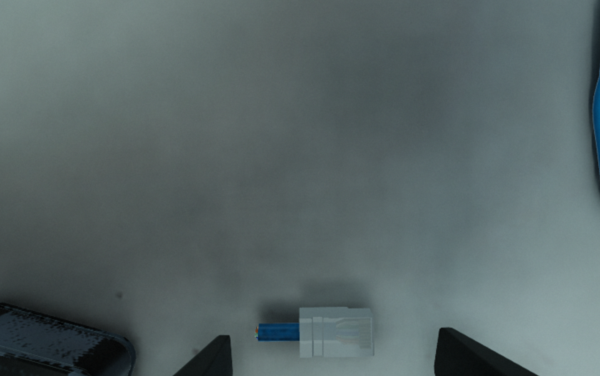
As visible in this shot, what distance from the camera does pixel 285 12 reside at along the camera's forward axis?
0.321 feet

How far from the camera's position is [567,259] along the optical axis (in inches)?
3.91

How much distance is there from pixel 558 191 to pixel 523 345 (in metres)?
0.050

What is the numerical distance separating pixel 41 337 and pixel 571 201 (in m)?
0.163

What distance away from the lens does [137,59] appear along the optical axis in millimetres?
99

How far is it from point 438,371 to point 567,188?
6.9cm

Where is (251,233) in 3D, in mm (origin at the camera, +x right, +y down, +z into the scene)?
(-15, 14, 100)

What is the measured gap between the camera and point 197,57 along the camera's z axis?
9.8 centimetres

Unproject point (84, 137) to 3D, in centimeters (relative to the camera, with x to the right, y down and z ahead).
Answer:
(-6.7, -1.6, 10.0)

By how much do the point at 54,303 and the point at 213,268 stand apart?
2.04 inches

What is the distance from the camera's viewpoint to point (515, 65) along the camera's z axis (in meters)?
0.098

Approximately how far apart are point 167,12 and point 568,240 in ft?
0.472

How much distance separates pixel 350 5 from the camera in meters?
0.098

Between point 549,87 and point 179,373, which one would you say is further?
point 549,87

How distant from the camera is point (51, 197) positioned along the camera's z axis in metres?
0.100

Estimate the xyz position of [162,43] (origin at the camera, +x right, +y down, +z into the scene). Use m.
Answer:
(-0.043, -0.045, 0.098)

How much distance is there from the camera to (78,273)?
101 millimetres

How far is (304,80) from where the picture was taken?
9.8cm

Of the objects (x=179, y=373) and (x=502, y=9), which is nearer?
(x=179, y=373)

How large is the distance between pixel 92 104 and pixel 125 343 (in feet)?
0.245

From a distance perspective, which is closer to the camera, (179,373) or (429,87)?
(179,373)
